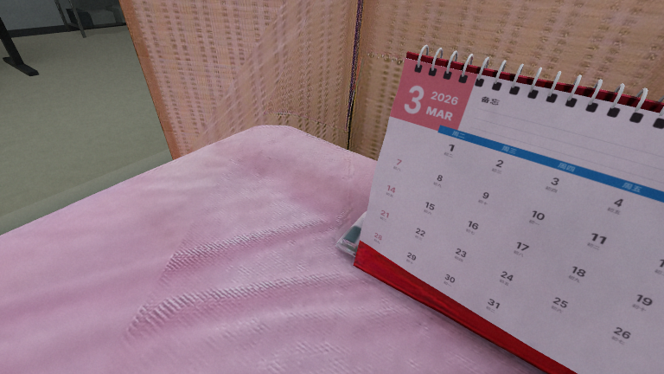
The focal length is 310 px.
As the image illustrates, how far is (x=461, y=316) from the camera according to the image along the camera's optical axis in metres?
0.228

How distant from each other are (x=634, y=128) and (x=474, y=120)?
0.069m

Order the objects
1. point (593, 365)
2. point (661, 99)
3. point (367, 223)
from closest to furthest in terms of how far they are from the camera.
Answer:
point (661, 99), point (593, 365), point (367, 223)

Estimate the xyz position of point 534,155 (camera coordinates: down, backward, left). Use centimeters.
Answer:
(-1.7, -16.8, -10.9)

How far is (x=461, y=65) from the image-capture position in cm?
17.7

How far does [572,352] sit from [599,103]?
13.4 centimetres

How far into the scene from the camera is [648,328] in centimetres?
15.5

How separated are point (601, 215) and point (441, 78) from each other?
4.27 inches

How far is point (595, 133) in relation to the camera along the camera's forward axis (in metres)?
0.153

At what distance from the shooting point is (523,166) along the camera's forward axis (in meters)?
0.171

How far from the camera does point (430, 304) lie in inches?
9.42

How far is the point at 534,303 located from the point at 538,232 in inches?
1.68

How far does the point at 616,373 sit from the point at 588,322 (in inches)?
1.11

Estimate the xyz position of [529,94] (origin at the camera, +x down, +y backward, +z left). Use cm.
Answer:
(-4.8, -16.2, -10.3)

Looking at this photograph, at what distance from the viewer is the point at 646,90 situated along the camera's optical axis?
141 millimetres

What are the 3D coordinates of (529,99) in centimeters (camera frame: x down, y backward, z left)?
(-4.6, -16.3, -10.3)

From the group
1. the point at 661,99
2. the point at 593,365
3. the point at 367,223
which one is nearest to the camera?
the point at 661,99

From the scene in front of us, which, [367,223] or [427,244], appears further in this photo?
[367,223]

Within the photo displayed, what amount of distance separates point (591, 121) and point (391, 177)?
0.363 ft

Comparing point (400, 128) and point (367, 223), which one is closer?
point (400, 128)

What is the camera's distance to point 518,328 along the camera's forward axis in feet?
0.616

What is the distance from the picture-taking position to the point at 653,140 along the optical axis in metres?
0.143

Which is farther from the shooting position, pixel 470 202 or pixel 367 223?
pixel 367 223
